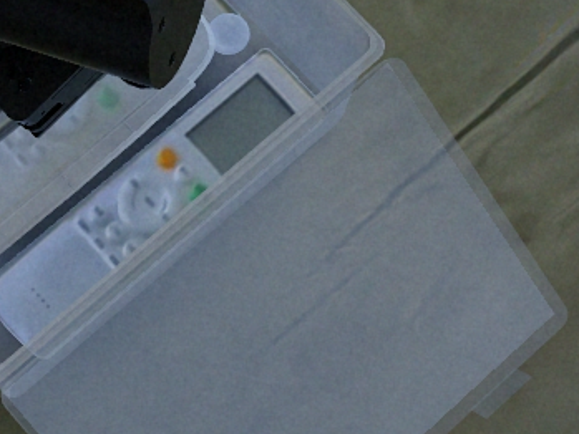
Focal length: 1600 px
the spot at pixel (549, 192) range from camera - 856 mm
the spot at pixel (501, 90) depth from viewpoint - 870 mm
estimated depth of the spot at pixel (63, 277) - 800 mm
viewer distance to the spot at pixel (476, 115) - 865 mm
the spot at pixel (564, 158) camera distance - 862 mm
